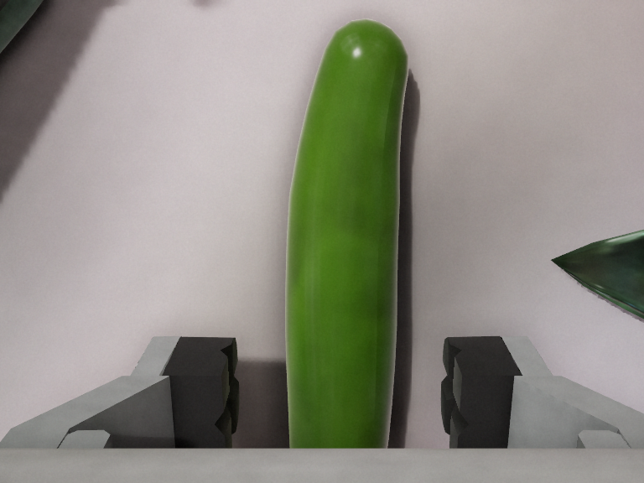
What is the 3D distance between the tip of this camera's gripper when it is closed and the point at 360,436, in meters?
0.01

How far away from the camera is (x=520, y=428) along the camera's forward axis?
0.347 ft

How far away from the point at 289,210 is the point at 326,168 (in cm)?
1.2

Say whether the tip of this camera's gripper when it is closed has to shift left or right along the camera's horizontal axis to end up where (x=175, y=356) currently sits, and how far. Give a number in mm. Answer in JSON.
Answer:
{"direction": "left", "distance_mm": 28}

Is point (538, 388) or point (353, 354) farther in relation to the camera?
point (353, 354)

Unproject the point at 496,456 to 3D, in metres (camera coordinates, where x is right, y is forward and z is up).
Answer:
(0.019, 0.072, -0.023)

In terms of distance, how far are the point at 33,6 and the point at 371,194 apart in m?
0.07

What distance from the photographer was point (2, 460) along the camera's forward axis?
71 millimetres

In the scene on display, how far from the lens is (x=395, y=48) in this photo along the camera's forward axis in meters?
0.11

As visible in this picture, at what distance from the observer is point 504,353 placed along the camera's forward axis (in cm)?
11.3

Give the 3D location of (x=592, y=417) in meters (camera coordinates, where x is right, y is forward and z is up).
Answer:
(0.037, 0.093, -0.024)

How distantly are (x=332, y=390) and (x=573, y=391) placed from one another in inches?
1.67

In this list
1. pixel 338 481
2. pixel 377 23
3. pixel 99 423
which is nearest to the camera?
pixel 338 481

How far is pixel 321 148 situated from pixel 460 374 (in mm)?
44

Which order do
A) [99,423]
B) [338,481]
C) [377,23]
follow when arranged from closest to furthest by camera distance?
1. [338,481]
2. [99,423]
3. [377,23]

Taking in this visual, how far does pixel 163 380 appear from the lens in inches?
4.13

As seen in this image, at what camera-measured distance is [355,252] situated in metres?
0.12

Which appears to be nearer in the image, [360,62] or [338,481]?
[338,481]

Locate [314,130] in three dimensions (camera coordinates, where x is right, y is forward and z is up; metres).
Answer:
(-0.001, 0.116, 0.019)

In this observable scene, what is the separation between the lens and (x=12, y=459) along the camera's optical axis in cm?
7.2

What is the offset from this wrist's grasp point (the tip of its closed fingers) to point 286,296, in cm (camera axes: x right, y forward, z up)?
(-1.0, 0.0, 1.3)

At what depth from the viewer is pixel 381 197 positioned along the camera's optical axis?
11.8 cm

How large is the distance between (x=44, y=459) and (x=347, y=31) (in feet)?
0.26

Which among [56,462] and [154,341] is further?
[154,341]

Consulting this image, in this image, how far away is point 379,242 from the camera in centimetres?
11.9

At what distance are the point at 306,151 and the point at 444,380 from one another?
0.05m
